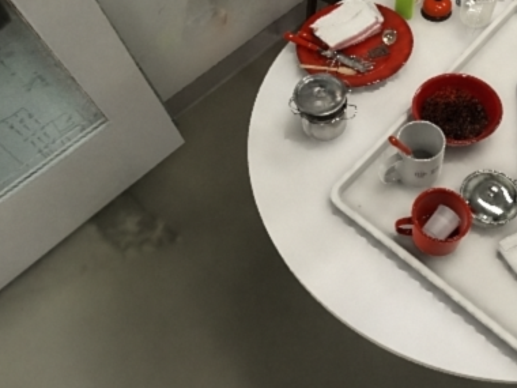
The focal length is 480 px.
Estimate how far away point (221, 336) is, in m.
1.447
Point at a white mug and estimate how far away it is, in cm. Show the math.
Location: (433, 136)
Endpoints: (407, 185), (418, 121)
Size in pixels = √((418 − 407)² + (185 − 121)²) = 65 px
Physical size ≈ 11.6 cm
Depth = focal length × physical size ÷ size in pixels = 480 × 11.6 ÷ 65 = 85.7 cm
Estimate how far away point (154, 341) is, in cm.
145.8
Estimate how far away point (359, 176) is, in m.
0.877
